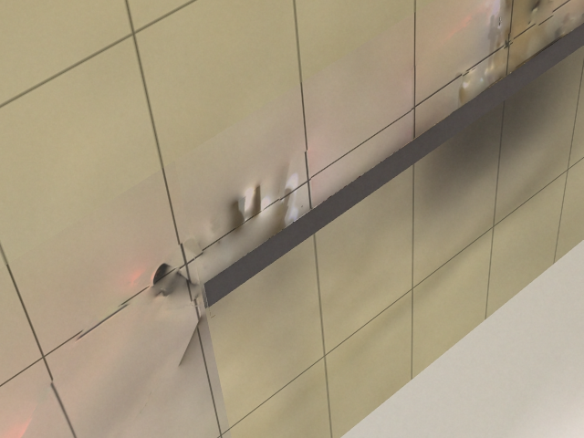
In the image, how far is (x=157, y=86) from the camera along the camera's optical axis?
1973 mm

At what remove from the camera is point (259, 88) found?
2.17 meters

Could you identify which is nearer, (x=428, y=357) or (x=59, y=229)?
(x=59, y=229)

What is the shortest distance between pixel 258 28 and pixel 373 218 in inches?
30.70

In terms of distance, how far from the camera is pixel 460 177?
290.2cm

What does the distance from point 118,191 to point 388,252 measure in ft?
3.27

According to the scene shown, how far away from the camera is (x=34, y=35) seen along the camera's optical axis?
5.680 ft

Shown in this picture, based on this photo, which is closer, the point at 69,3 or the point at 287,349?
the point at 69,3

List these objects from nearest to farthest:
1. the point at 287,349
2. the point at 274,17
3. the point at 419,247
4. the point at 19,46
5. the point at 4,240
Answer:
the point at 19,46, the point at 4,240, the point at 274,17, the point at 287,349, the point at 419,247

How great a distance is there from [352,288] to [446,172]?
1.264 ft

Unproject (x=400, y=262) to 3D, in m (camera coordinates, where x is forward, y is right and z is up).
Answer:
(2.922, 0.287, -0.115)

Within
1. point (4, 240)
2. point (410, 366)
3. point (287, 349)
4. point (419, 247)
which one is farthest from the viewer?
point (410, 366)

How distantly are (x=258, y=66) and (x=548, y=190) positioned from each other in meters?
1.47

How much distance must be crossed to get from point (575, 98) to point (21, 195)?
1.78 metres

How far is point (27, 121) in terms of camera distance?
1.81m

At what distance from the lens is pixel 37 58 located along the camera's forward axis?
1.76 metres

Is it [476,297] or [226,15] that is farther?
[476,297]

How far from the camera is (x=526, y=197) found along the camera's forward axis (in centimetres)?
323.3

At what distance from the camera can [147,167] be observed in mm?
2067

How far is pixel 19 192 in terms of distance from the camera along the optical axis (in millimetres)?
1883

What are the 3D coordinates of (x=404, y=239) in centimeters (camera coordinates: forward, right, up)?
(287.5, 29.4, -5.4)

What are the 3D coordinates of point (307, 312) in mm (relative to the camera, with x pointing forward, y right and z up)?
(2738, 40, -233)

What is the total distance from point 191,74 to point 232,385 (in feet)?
3.09
